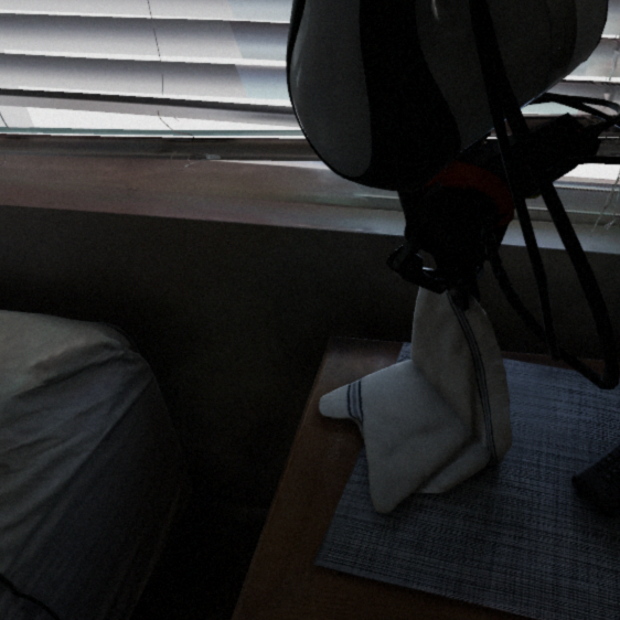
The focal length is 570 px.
nearer item, the white kitchen towel @ <424, 413> vs the surface at <102, 237>	The white kitchen towel @ <424, 413>
the white kitchen towel @ <424, 413> distance from the surface at <435, 143>	42.0 cm
the surface at <12, 574> observed depth	59.0 cm
depth at the surface at <435, 143>	26.5 cm
